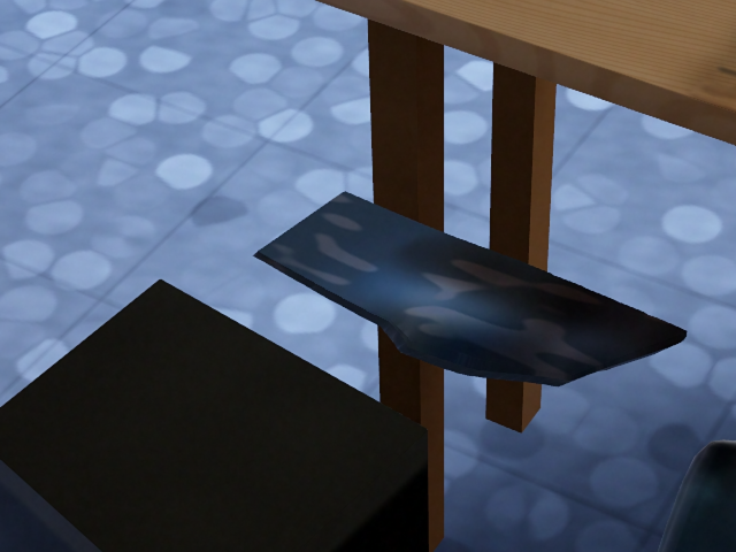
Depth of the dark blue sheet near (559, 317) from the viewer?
Approximately 153 centimetres.
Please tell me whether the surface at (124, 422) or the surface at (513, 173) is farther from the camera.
The surface at (513, 173) is more distant.
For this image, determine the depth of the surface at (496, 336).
Around 153 centimetres.
